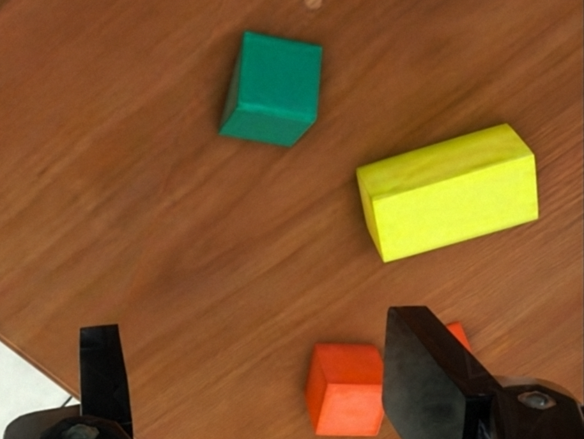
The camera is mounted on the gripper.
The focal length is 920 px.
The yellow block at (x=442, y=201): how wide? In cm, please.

3.9cm

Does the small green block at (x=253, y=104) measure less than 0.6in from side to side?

No

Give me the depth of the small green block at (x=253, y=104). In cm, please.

32.3cm

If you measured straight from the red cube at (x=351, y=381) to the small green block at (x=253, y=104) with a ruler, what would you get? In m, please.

0.132m

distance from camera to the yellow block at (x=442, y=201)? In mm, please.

342mm

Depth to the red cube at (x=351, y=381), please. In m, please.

0.395m

